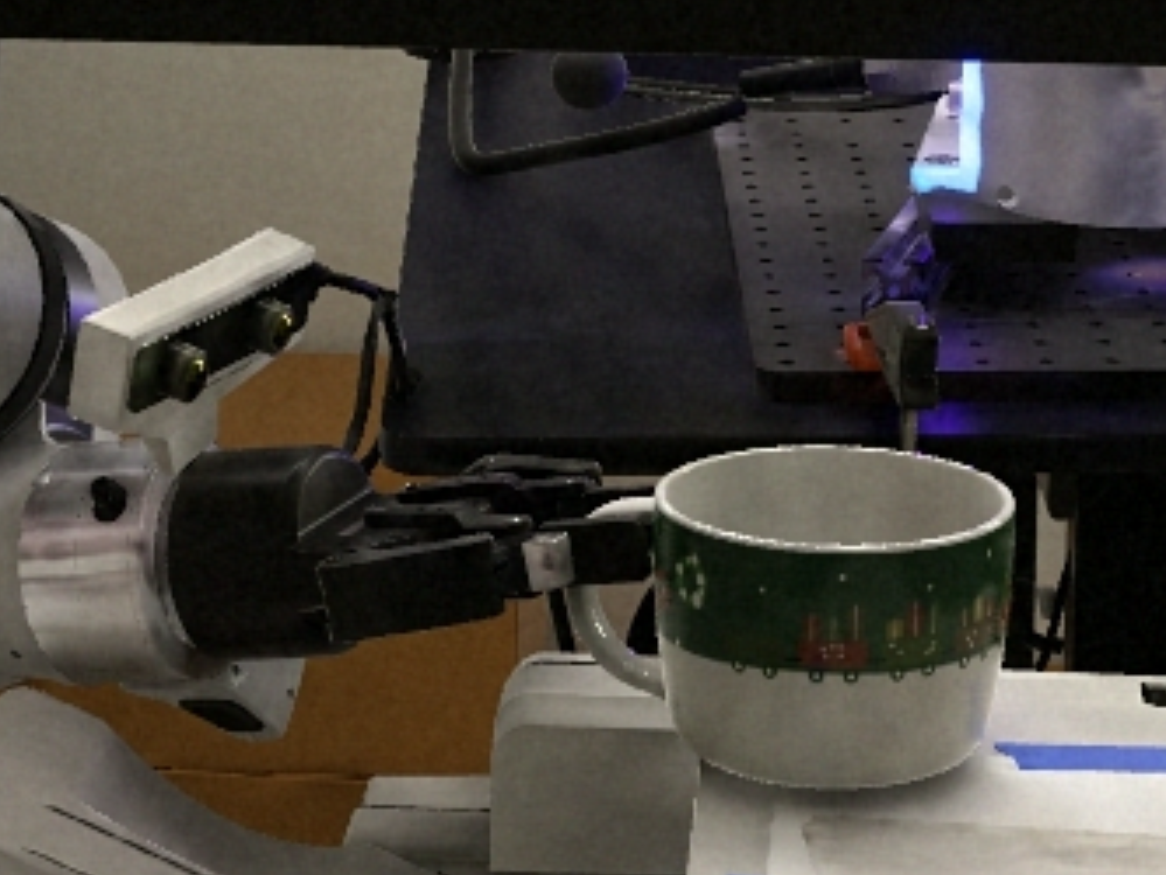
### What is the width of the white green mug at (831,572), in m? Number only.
0.15

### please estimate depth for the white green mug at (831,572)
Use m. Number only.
1.44

